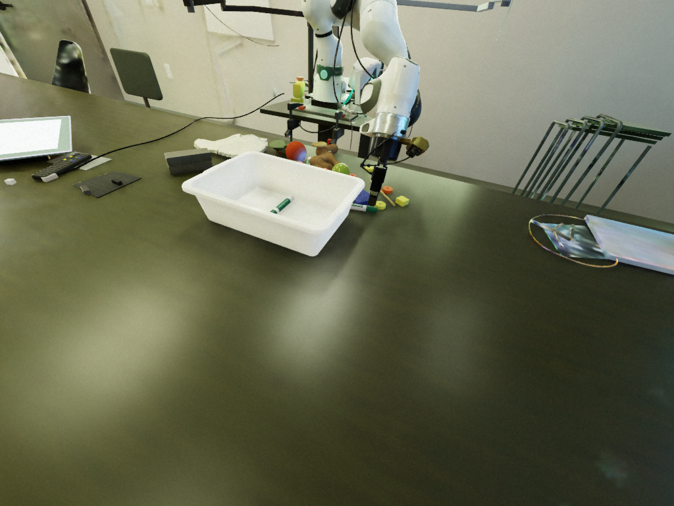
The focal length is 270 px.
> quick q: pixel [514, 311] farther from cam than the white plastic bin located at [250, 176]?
no
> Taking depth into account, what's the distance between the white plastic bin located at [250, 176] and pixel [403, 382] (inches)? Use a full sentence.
The direct distance between the white plastic bin located at [250, 176] and pixel [403, 382] works out to 26.5in.
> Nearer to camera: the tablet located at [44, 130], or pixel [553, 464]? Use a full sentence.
Of the tablet located at [44, 130] and pixel [553, 464], the lower depth value goes to pixel [553, 464].
